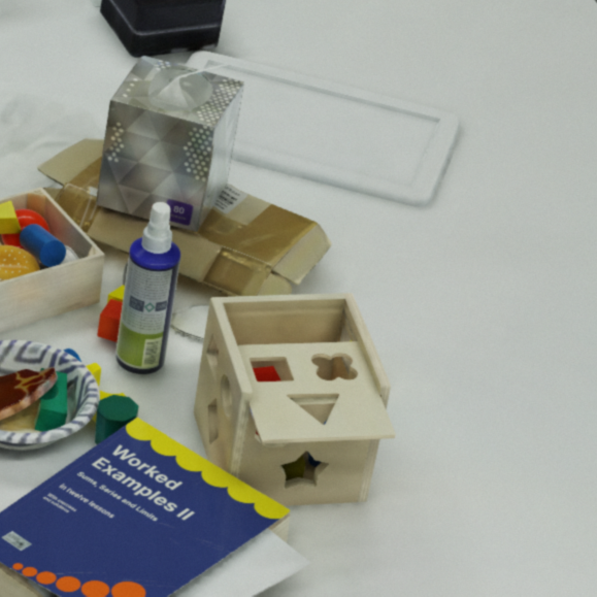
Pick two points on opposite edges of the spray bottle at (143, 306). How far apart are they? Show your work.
Real size: about 4.9 cm
Edge pixels: (122, 303), (172, 310)
Size in pixels = sqrt((172 - 122)^2 + (310 - 303)^2) = 50 px
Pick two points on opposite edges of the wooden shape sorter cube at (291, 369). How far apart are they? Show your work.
Real size: about 19.7 cm
Edge pixels: (289, 294), (297, 505)
Size in pixels = sqrt((297 - 289)^2 + (505 - 294)^2) = 211 px
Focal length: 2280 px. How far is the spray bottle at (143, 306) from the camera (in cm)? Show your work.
Depth = focal length * real size / size in pixels = 2280 * 4.9 / 50 = 223.4 cm
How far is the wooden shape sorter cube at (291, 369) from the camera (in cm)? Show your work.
Depth = focal length * real size / size in pixels = 2280 * 19.7 / 211 = 212.9 cm
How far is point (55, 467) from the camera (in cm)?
214.1
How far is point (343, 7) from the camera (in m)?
2.908
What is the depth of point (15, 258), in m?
2.313
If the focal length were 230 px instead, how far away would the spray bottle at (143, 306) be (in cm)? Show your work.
Depth = focal length * real size / size in pixels = 230 * 4.9 / 50 = 22.5 cm
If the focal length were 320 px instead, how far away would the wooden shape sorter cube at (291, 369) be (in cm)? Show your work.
Depth = focal length * real size / size in pixels = 320 * 19.7 / 211 = 29.9 cm
